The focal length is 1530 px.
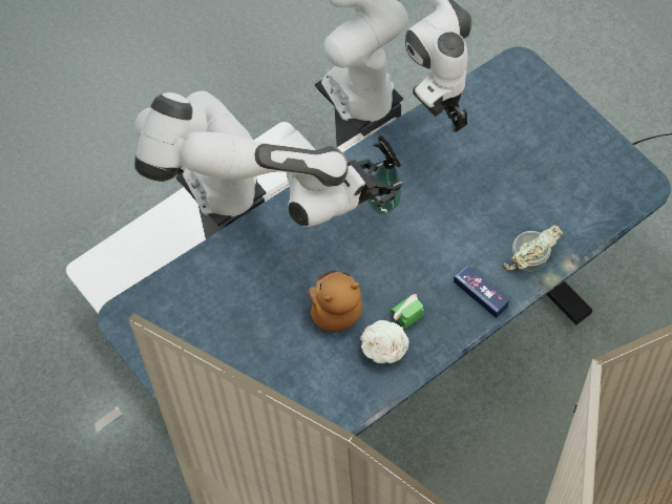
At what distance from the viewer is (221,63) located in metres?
5.449

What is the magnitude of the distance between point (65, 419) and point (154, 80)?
130.4cm

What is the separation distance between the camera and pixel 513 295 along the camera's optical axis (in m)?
4.146

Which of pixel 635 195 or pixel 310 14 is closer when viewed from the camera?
pixel 635 195

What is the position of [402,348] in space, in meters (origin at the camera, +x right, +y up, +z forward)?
(0.174, -0.251, 4.003)

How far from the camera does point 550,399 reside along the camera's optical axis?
4797mm

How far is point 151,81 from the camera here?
5.421 meters

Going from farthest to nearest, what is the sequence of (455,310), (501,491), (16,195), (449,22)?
1. (16,195)
2. (501,491)
3. (455,310)
4. (449,22)

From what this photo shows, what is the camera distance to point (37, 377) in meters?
4.888

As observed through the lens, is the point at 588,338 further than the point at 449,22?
Yes

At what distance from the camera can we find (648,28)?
5.463 meters

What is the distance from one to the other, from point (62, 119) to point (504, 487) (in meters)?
2.010

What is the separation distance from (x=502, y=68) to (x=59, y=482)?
6.055 ft

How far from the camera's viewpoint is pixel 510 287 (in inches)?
163.70

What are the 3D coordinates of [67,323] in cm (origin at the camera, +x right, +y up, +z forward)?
(-87.2, -23.4, 497.5)

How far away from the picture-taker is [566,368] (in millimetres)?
4846

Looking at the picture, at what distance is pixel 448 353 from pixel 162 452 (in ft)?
3.735
